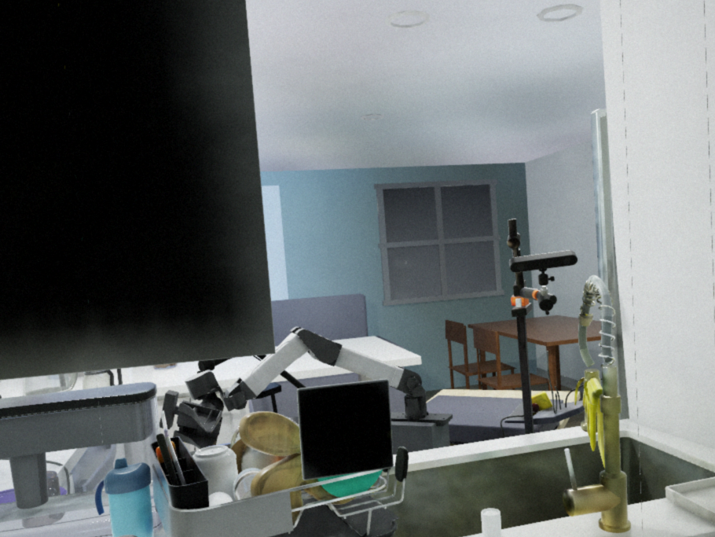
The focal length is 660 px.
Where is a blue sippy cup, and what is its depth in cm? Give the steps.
Pixel: (125, 482)
Opposite edges: (95, 506), (151, 503)
Span in the image = √((151 - 95)² + (506 - 503)²) = 56 px
True span ≈ 9.7 cm
Depth = focal length × true span / span in the image = 660 × 9.7 / 56 = 114.3 cm
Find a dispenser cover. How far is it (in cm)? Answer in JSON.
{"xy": [134, 396], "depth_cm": 116.0}
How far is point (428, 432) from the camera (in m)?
1.801
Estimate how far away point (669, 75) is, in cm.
143.3
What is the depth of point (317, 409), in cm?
86.0
